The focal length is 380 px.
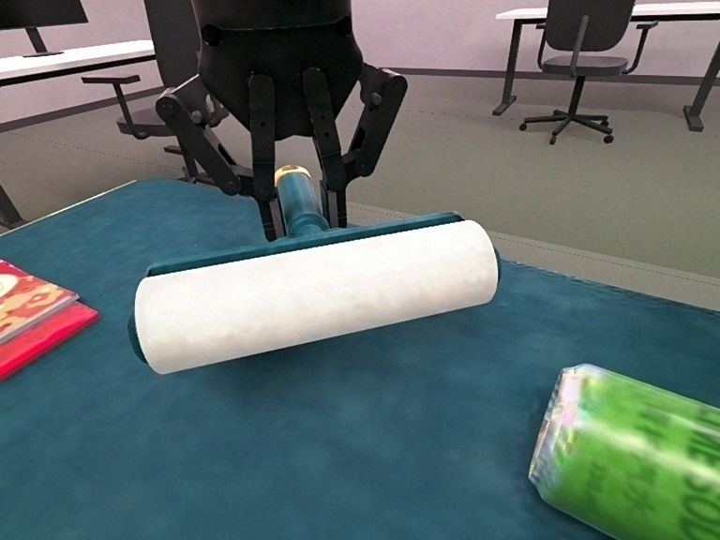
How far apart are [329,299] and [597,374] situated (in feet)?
0.36

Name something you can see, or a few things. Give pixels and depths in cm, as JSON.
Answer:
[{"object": "lint roller", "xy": [442, 273], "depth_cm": 17.5}]

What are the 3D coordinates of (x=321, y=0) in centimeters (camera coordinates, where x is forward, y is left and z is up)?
(16.2, 1.6, 11.4)

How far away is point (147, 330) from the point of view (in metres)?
0.15

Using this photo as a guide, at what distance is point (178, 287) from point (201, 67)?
108mm

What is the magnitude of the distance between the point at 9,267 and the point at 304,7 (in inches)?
13.04

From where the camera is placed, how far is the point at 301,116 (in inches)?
8.17

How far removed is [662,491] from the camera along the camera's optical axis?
4.71 inches

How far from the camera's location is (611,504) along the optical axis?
0.13m

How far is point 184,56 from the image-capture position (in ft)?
5.55

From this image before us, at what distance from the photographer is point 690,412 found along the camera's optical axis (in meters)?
0.13

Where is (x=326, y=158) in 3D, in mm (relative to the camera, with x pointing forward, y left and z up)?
(223, 19, 65)

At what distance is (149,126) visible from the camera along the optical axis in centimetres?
179.8

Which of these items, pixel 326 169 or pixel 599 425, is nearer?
pixel 599 425

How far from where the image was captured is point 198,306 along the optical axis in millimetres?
157

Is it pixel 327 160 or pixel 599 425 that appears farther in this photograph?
pixel 327 160

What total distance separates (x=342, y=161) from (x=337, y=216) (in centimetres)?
3.6

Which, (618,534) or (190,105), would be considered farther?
(190,105)
